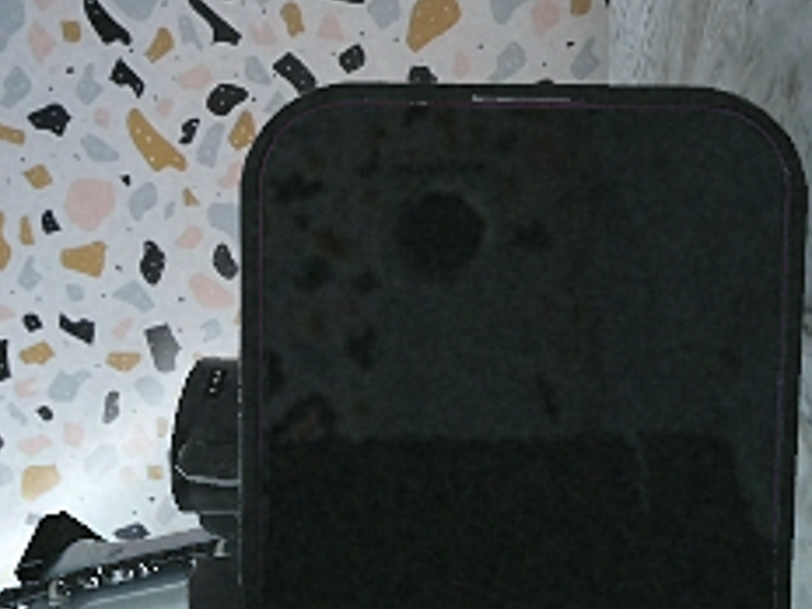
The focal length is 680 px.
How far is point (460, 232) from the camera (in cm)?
9.0
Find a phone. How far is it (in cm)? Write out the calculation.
Pixel: (554, 565)
Edge pixels: (259, 517), (776, 517)
Size in pixels = 776 - 259 = 517 px
True size ~ 7.0 cm
Depth = focal length * true size / size in pixels = 680 * 7.0 / 517 = 9.2 cm
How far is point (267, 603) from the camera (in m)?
0.09
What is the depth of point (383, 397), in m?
0.09
